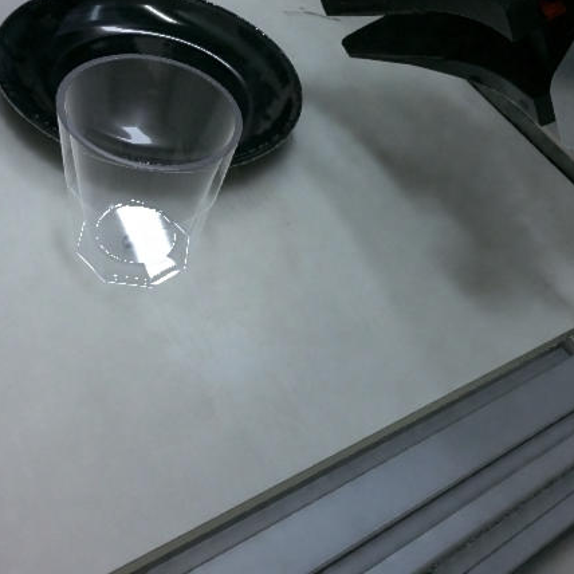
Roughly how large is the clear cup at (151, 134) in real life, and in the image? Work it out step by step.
Real size ≈ 8.8 cm
Endpoints: (142, 55), (169, 277)
Apparent size = √((169 - 142)² + (277 - 55)²) = 224 px
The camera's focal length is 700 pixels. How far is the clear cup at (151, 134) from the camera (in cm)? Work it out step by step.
Distance = focal length · real size / apparent size = 700 · 8.8 / 224 = 27.5 cm
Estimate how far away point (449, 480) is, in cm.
28.2
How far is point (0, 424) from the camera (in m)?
0.235
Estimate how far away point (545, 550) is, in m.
1.015
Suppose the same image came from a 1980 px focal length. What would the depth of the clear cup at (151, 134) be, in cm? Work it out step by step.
Distance = focal length · real size / apparent size = 1980 · 8.8 / 224 = 77.8 cm
